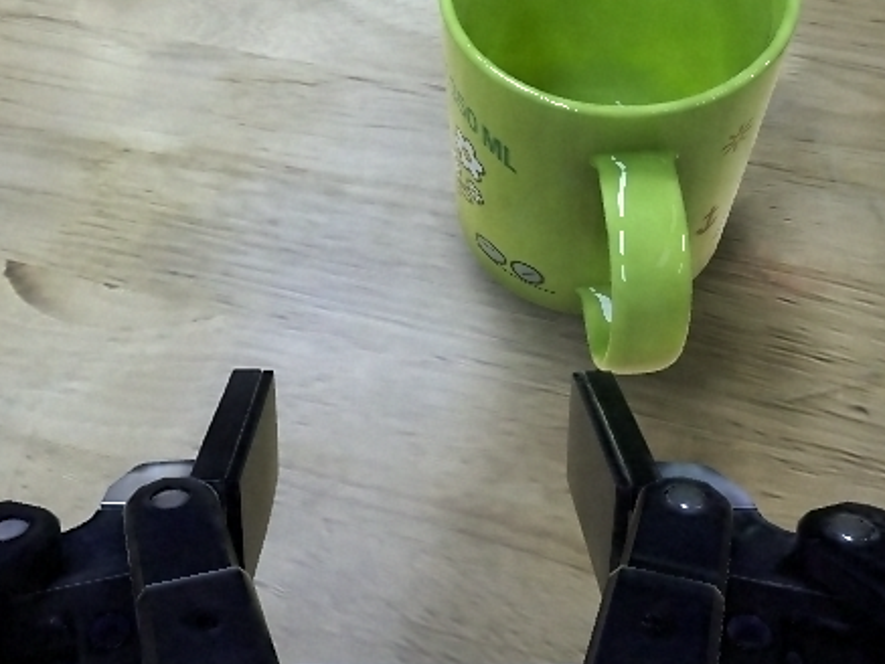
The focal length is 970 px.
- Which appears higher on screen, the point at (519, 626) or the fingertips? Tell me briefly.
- In the picture, the fingertips appear higher than the point at (519, 626).
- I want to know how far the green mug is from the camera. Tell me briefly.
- The scene depth at the green mug is 0.310 metres.
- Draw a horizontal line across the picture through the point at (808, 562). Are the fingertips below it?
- No.
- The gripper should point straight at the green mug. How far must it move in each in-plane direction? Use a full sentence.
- For a straight-on approach to the green mug, shift the end effector 0.050 metres right and 0.043 metres up.
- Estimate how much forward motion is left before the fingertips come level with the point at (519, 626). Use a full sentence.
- Along the tool axis, the point at (519, 626) sits beyond the tool tip by 0.047 metres.
